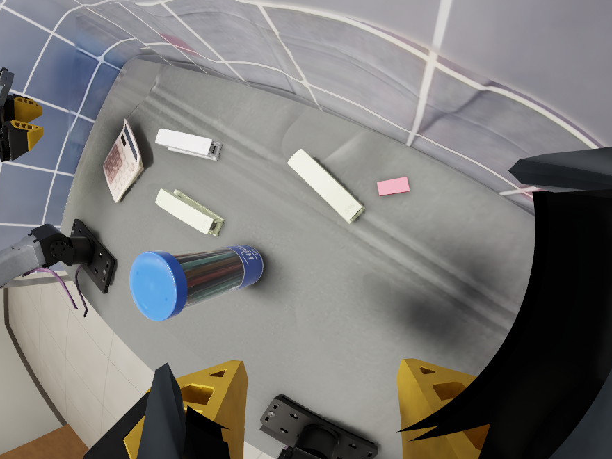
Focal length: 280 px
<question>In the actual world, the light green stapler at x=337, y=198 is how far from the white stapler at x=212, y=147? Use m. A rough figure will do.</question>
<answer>Approximately 0.23 metres.</answer>
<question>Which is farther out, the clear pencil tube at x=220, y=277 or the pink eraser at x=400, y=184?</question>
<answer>The pink eraser.</answer>
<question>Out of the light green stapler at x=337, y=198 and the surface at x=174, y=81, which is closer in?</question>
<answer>The light green stapler at x=337, y=198.</answer>
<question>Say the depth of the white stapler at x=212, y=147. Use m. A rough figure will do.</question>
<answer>Approximately 0.43 metres.</answer>
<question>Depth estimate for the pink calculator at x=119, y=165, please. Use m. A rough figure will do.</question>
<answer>Approximately 0.50 metres.</answer>
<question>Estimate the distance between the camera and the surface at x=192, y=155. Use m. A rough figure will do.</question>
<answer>Approximately 0.47 metres.</answer>
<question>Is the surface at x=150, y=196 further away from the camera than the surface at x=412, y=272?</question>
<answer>Yep.</answer>
